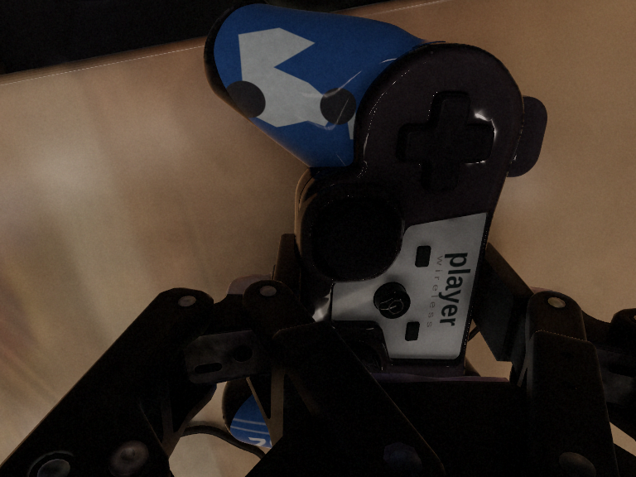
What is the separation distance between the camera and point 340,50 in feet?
0.385

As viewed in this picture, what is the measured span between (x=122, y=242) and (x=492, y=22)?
0.554 feet

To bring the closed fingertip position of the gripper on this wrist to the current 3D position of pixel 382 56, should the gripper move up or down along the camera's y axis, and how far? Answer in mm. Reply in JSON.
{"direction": "up", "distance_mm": 50}

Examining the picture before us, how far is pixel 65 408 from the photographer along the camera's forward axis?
0.257ft

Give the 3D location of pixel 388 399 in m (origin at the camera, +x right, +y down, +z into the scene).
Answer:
(0.012, 0.026, 0.079)

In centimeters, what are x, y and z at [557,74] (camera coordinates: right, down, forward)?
(9.8, -6.7, 19.8)

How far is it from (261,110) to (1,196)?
0.393 feet

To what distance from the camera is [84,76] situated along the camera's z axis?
0.560ft

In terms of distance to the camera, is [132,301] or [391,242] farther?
[132,301]

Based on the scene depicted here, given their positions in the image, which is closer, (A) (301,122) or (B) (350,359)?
(B) (350,359)

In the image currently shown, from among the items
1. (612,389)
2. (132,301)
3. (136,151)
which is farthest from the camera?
(132,301)

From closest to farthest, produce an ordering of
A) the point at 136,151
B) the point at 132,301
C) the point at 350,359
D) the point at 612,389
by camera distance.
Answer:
1. the point at 350,359
2. the point at 612,389
3. the point at 136,151
4. the point at 132,301

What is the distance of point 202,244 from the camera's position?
0.666 feet

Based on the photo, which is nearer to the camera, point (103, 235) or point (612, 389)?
point (612, 389)

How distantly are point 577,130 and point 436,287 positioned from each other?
116mm

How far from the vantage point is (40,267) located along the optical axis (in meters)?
0.196

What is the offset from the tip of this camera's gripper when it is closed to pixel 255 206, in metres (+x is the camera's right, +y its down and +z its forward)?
(-0.048, -0.019, 0.032)

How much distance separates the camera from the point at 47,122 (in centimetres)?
17.5

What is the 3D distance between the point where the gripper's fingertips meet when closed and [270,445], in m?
0.079

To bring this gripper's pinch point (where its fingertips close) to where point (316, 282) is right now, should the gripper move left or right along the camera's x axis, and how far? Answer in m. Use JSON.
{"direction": "left", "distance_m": 0.022}

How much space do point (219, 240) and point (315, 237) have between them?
8.7 centimetres

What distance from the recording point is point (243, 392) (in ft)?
0.576

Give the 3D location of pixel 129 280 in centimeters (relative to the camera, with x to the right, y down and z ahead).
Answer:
(-7.9, 1.8, 20.4)

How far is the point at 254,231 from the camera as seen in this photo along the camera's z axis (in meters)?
0.204

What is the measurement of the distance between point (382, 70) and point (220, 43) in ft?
0.138

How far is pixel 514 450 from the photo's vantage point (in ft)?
0.258

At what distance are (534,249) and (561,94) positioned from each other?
7.1 cm
